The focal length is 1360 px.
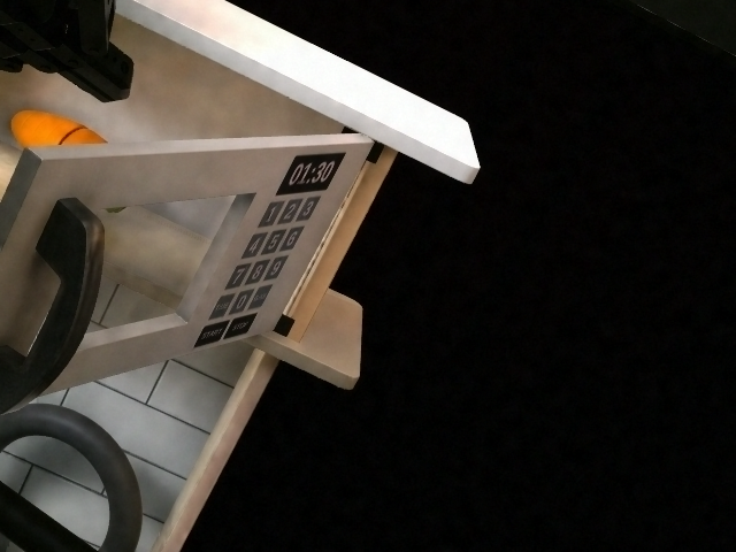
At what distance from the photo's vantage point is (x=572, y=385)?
1.707 metres

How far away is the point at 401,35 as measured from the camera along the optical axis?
155.4cm

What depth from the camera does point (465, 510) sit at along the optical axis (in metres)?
1.719

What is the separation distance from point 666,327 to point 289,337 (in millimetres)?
948

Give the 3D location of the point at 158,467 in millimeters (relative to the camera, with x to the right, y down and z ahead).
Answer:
(-138, 126, 897)

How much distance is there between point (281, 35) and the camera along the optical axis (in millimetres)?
807

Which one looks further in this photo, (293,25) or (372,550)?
(372,550)

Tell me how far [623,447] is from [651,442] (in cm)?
5.0

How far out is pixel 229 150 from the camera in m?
0.595

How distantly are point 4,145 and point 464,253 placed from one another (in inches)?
34.68

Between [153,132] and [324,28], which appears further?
[324,28]

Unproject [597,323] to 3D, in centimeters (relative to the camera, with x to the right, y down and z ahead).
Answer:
(28.3, 5.9, 168.0)

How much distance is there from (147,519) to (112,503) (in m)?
0.083

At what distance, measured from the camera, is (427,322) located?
1.669 metres

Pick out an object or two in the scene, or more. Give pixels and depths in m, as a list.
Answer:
- tap spout (128, 505): 0.830 m
- microwave door (77, 259): 0.506 m
- orange carrot (24, 122): 0.809 m

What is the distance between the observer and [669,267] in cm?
163.0

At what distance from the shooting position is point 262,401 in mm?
1729

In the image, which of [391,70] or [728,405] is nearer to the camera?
[391,70]
